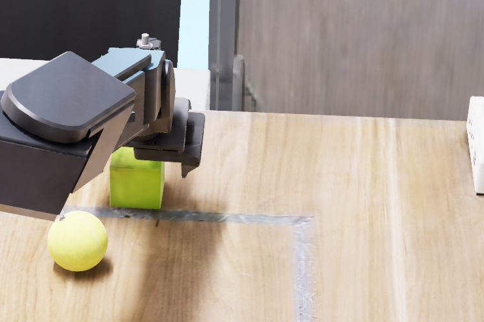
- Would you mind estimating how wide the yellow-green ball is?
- 0.2 feet.
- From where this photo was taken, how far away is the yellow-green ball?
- 6.8 feet.
